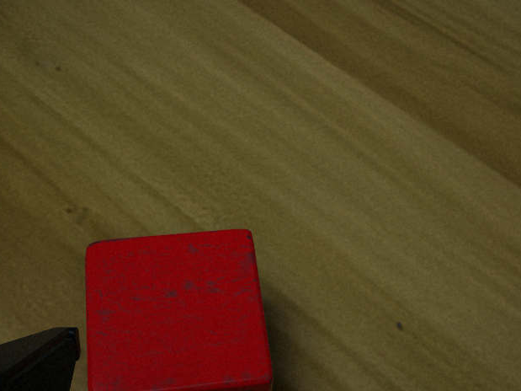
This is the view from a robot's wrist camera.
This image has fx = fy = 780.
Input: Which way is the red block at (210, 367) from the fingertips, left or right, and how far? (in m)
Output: Probably 0.021 m left.
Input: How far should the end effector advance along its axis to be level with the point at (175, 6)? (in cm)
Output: 18.5 cm in the pointing direction.
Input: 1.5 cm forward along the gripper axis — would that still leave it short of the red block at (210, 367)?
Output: Yes.
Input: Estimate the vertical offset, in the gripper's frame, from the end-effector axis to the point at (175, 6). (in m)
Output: Go 0.017 m up.
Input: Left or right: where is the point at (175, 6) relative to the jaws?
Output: Left.
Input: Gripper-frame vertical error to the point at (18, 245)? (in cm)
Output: It's 3.4 cm down in the gripper's frame.
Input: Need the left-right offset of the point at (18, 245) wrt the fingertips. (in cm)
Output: Maybe 8.3 cm left.
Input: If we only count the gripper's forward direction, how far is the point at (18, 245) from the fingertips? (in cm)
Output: 9.6 cm from the fingertips.
